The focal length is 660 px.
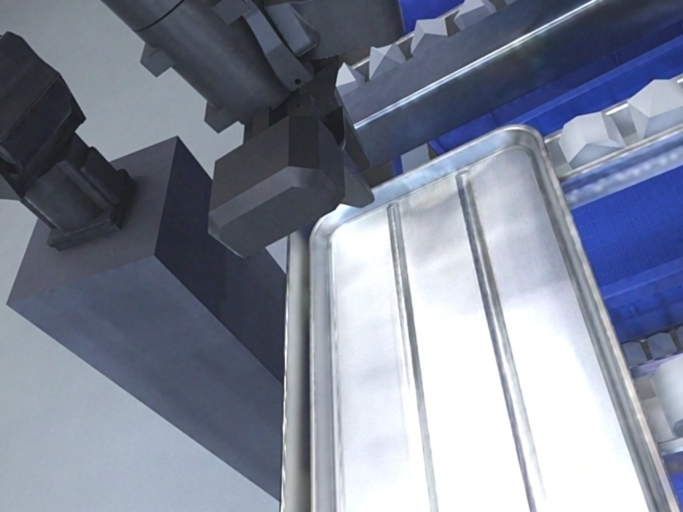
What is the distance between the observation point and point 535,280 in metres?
0.313

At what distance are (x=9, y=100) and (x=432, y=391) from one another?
33.0 centimetres

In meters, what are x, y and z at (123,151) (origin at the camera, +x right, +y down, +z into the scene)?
(-0.735, -0.353, 2.210)

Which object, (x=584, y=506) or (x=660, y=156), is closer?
(x=584, y=506)

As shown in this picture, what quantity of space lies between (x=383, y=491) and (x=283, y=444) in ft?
0.168

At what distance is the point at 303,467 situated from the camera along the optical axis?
31.5cm

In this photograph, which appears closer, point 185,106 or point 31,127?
point 31,127

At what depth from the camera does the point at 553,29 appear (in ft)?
1.274

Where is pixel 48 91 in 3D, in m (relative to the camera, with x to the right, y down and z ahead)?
(-0.202, -0.114, 0.453)

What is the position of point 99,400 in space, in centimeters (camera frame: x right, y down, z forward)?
(-56.8, 33.8, 153.9)

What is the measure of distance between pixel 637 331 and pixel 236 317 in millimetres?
544

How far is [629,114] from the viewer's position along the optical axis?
36.3 cm

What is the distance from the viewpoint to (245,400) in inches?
25.82

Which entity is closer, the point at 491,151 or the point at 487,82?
the point at 491,151

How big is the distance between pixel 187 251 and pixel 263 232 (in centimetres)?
26.8

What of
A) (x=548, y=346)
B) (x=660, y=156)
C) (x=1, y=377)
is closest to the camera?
(x=548, y=346)

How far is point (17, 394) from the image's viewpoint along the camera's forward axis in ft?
5.472

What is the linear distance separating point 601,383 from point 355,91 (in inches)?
10.75

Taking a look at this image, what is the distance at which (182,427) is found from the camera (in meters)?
0.695

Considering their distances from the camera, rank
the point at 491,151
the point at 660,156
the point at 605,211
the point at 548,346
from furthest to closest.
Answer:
1. the point at 605,211
2. the point at 491,151
3. the point at 660,156
4. the point at 548,346

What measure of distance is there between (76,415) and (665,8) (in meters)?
1.503

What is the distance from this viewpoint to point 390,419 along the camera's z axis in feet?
1.032

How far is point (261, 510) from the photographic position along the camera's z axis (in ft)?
3.941
